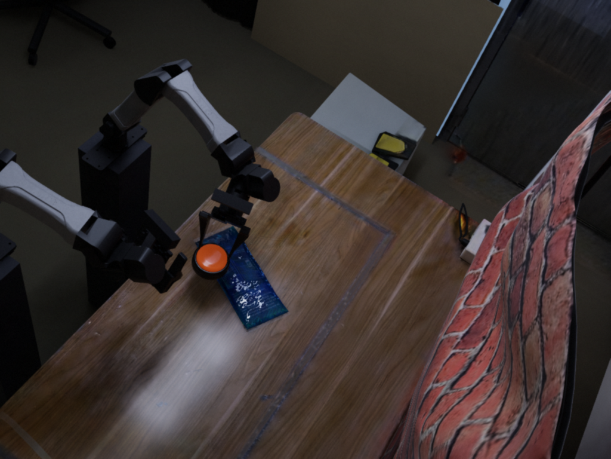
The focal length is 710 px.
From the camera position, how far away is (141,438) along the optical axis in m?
1.519

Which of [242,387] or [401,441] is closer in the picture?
[401,441]

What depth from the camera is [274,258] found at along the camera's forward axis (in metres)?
1.856

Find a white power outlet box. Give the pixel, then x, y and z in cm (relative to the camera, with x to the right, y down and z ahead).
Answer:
(471, 248), at (46.1, 5.2, 195.8)

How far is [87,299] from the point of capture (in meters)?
2.624

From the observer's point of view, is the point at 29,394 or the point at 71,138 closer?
the point at 29,394

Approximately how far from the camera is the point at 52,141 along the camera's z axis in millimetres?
3001

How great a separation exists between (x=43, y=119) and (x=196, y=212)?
150.5 cm

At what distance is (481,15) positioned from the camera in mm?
2896

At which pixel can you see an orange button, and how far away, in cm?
(207, 268), 164.8 cm

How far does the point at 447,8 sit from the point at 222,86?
1.116 meters

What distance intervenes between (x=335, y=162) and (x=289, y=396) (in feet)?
2.466

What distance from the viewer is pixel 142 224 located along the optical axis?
4.611 feet

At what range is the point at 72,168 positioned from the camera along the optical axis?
2.944m

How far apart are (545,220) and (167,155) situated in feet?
7.408

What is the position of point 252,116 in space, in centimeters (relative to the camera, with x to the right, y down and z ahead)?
(-25.0, -53.1, 333.3)

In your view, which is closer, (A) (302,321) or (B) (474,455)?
(B) (474,455)

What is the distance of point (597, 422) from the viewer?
2.683 metres

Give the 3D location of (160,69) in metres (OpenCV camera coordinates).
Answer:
(-0.334, -0.369, 1.629)
